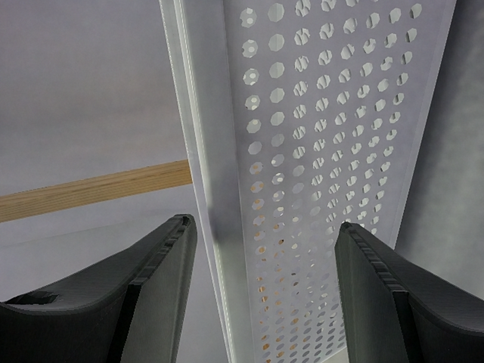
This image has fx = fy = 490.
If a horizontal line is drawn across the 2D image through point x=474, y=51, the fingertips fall below it.
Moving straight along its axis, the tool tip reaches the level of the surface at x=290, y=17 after 2.8 centimetres.
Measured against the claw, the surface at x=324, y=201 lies right.
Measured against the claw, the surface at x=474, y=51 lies right.
